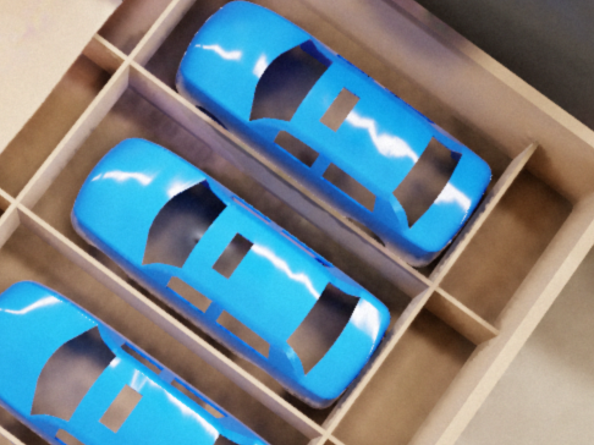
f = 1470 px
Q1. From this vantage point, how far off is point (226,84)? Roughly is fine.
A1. 56 cm.

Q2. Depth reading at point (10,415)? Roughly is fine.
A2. 55 cm.

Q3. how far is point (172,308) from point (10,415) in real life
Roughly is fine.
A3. 7 cm.

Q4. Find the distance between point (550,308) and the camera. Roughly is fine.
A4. 109 cm.

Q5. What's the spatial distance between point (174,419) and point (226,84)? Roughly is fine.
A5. 13 cm.

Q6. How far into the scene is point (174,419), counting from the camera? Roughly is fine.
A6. 52 cm.

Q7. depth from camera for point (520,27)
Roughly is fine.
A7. 55 cm.

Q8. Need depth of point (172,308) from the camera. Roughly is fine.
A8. 56 cm.

